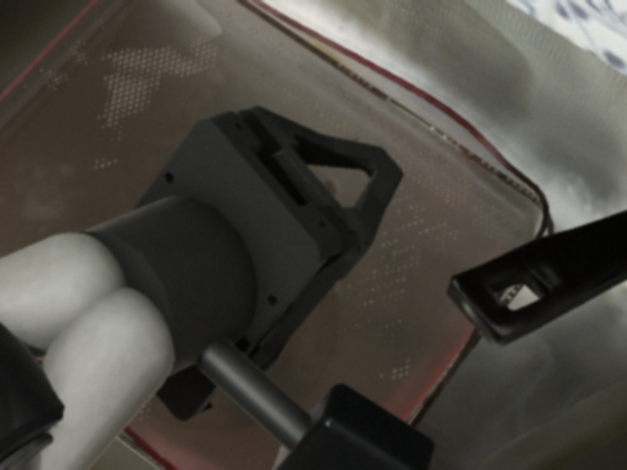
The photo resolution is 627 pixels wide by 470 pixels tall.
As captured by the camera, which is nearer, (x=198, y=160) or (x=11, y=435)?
(x=11, y=435)

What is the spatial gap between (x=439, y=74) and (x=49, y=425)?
49.3 centimetres

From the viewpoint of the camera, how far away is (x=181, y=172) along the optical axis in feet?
2.715

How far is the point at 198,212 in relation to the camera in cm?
81.7

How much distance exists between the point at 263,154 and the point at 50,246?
9.2 cm

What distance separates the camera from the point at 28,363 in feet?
2.532

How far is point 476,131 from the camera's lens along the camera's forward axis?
118.4cm

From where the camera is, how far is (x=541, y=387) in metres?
1.171

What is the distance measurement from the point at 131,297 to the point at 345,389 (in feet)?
0.264

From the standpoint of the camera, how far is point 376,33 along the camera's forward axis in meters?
1.225

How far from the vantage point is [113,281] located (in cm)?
78.8

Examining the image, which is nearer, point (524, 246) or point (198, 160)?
point (198, 160)

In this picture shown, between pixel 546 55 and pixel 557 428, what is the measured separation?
609mm

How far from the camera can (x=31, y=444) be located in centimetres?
76.0

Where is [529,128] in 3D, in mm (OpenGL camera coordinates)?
(107, 53, -1187)

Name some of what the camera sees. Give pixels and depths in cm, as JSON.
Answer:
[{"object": "pan", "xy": [591, 257], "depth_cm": 92.8}]

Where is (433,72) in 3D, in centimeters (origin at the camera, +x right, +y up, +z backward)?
(6.1, 8.2, -121.4)

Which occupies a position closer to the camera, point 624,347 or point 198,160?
point 198,160
